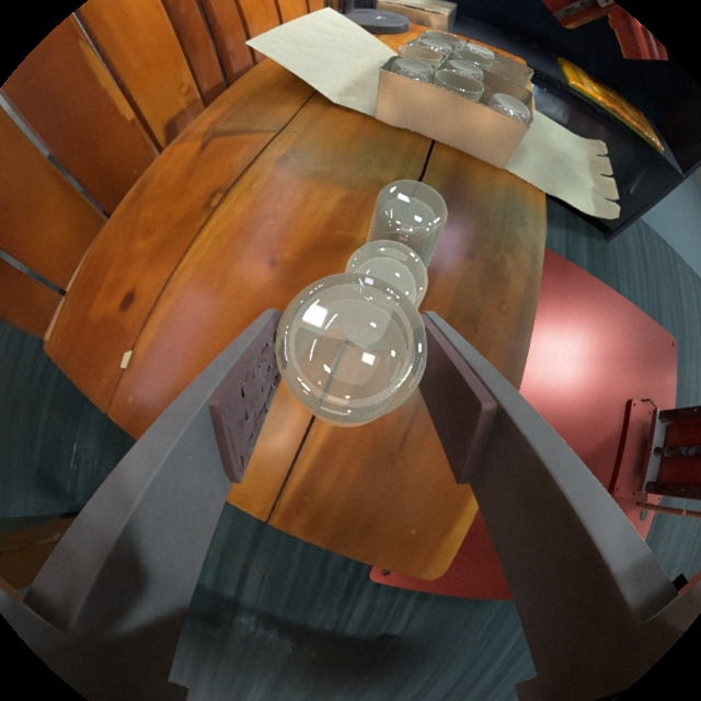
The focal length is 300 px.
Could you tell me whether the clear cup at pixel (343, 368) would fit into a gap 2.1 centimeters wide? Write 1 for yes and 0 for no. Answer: 0
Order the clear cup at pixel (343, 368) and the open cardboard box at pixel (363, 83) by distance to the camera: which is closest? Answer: the clear cup
